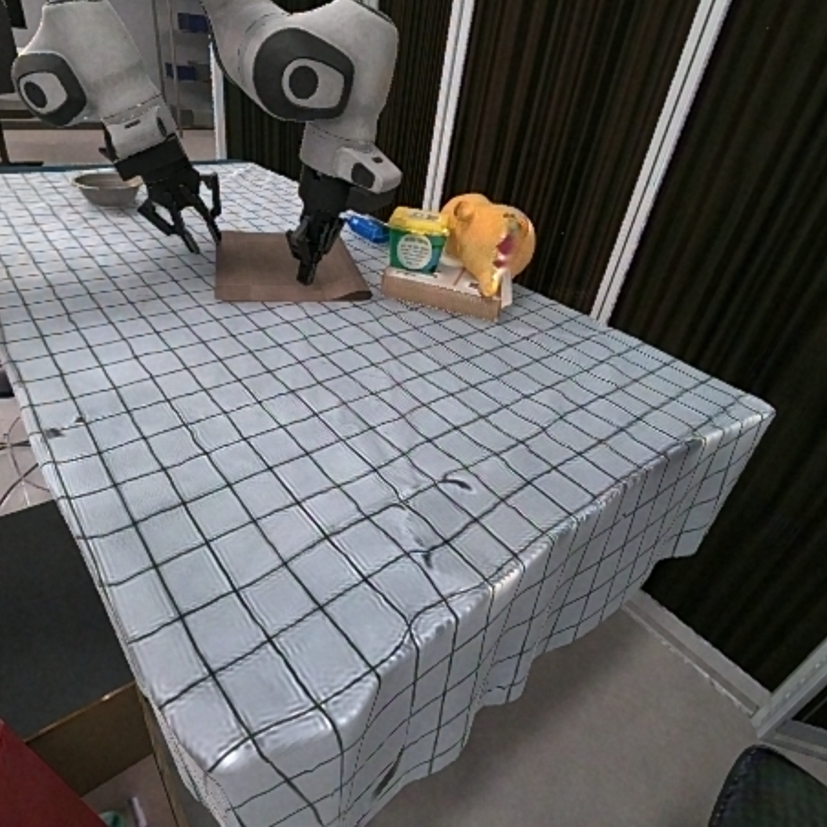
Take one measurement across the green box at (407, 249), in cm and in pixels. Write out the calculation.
Real size ≈ 7.5 cm
Opposite edges: (390, 247), (440, 255)
Size in pixels = √((440 − 390)² + (255 − 247)²) = 51 px
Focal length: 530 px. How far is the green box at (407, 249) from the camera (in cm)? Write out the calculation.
Depth = focal length × real size / size in pixels = 530 × 7.5 / 51 = 77.9 cm
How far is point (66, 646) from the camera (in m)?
0.892
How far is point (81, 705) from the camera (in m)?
0.819
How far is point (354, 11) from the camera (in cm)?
55.9
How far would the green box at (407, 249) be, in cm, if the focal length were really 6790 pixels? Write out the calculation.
Depth = focal length × real size / size in pixels = 6790 × 7.5 / 51 = 998.5 cm
